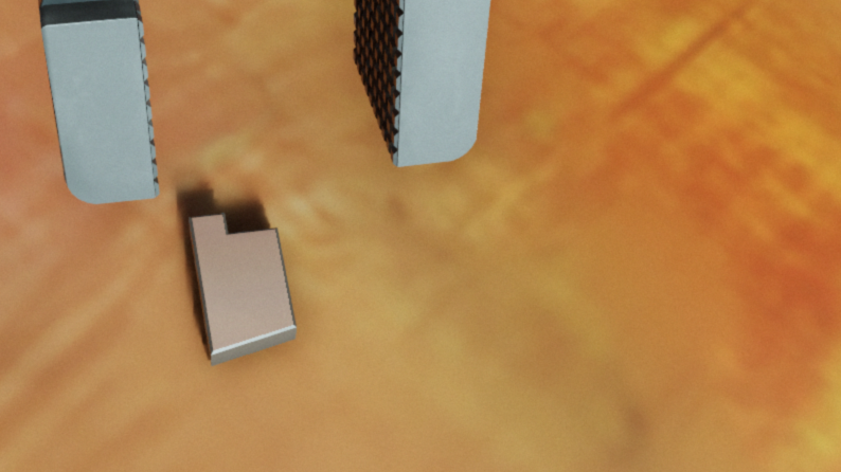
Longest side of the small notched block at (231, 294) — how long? I'd guess 1.4 centimetres.
